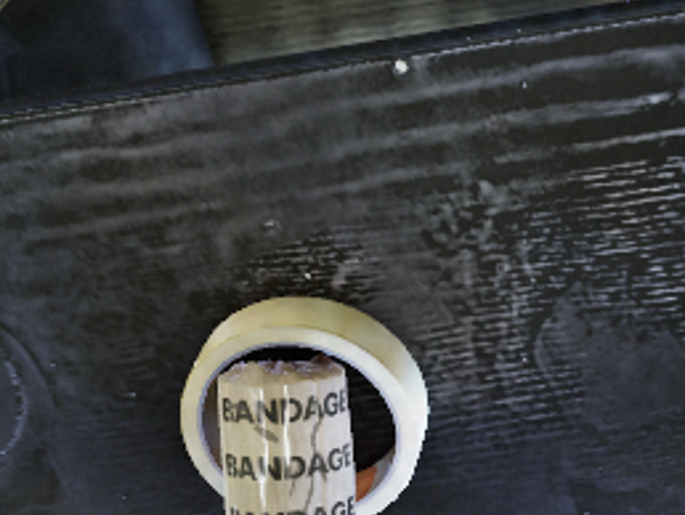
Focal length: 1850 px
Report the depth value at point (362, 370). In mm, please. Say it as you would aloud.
seven hundred millimetres
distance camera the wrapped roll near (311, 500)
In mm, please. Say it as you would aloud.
six hundred eighty-seven millimetres
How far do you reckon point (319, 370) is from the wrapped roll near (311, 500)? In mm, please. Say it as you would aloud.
forty-nine millimetres
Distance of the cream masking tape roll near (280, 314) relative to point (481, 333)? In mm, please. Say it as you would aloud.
seventy-eight millimetres
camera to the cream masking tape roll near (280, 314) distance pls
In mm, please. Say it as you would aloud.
seven hundred six millimetres
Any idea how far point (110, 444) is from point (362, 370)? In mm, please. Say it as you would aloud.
one hundred twenty-nine millimetres
